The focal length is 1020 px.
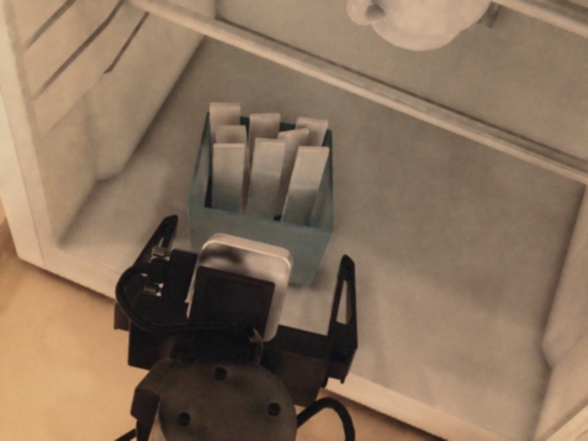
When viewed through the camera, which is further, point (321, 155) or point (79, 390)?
point (79, 390)

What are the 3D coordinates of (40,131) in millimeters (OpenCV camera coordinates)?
(-131, -46, 525)

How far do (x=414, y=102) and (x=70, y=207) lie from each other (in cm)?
22.9

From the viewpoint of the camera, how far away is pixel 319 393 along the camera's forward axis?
0.660 m

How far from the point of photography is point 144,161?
0.664 meters

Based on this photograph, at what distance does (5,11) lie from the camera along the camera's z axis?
434 mm

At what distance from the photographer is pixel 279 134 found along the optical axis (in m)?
0.563

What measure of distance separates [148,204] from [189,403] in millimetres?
255

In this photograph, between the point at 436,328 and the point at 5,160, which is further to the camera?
the point at 436,328

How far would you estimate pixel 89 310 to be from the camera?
67.1 centimetres

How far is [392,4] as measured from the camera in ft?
1.631

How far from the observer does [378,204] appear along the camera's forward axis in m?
0.667

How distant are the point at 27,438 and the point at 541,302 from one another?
332 millimetres

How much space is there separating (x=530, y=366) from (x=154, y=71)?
0.296m

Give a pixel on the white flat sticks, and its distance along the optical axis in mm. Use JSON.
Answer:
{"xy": [285, 183], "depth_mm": 612}

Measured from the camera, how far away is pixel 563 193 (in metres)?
0.687

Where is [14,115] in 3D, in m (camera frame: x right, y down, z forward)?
(-0.139, -0.052, 0.507)

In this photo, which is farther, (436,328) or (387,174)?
(387,174)
